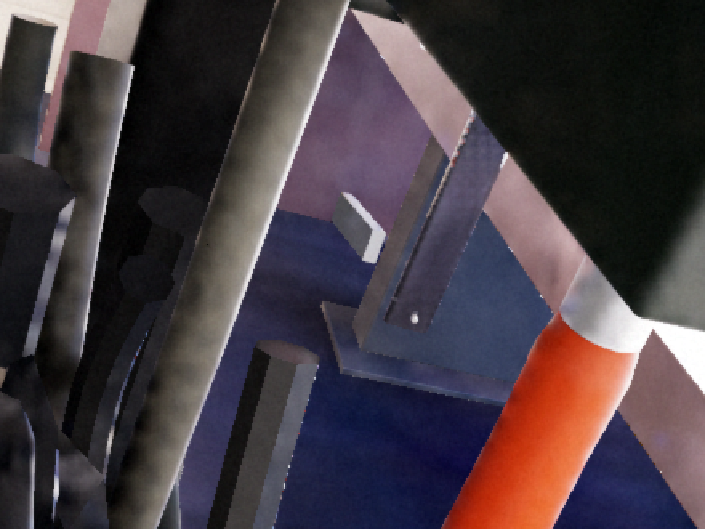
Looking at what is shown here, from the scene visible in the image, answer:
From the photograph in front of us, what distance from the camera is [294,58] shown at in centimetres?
11.4

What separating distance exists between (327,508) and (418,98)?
3.221 ft

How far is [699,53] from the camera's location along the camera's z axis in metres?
0.074

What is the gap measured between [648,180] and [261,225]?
5.5cm

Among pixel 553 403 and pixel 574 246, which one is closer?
pixel 553 403

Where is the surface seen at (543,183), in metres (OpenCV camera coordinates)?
(0.015, -0.006, 0.089)

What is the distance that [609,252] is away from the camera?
0.079 metres

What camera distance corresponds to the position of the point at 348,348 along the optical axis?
181.3 cm

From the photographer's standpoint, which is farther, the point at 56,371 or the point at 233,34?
the point at 233,34

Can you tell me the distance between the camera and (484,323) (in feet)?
6.018

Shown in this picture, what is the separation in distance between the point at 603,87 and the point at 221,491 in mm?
53

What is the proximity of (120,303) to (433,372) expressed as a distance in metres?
1.719

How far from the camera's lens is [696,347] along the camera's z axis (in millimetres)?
351

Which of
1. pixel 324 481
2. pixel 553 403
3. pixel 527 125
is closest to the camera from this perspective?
pixel 527 125

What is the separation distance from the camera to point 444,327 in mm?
1825

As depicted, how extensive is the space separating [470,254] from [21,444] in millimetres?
1677

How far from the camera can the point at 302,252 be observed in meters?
2.085

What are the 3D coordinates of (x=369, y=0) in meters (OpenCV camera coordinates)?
(0.003, -0.052, 0.230)

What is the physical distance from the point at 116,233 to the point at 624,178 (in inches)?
7.64

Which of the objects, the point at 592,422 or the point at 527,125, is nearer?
the point at 527,125

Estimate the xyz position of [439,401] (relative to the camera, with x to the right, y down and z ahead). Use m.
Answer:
(0.136, 0.214, 1.796)

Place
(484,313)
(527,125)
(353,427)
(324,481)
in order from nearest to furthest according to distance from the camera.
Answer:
(527,125), (324,481), (353,427), (484,313)

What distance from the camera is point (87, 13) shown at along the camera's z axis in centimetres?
196.2
